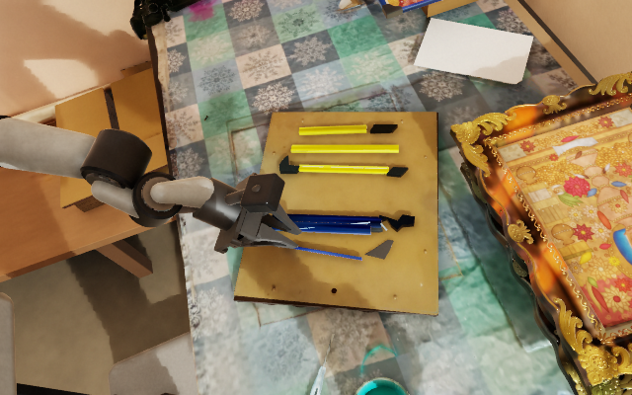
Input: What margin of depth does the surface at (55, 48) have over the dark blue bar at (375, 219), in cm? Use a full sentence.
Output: Along the depth axis, the surface at (55, 48) lies beyond the dark blue bar at (375, 219) by 54.3 cm.
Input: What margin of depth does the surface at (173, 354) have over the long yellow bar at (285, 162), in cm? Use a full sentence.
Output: Along the depth axis, the surface at (173, 354) lies beyond the long yellow bar at (285, 162) by 44.0 cm.
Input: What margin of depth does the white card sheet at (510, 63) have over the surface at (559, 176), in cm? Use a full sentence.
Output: Along the depth axis, the white card sheet at (510, 63) lies beyond the surface at (559, 176) by 21.2 cm.
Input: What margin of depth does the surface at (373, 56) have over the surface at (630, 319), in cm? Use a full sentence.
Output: Along the depth axis, the surface at (373, 56) lies beyond the surface at (630, 319) by 38.0 cm.
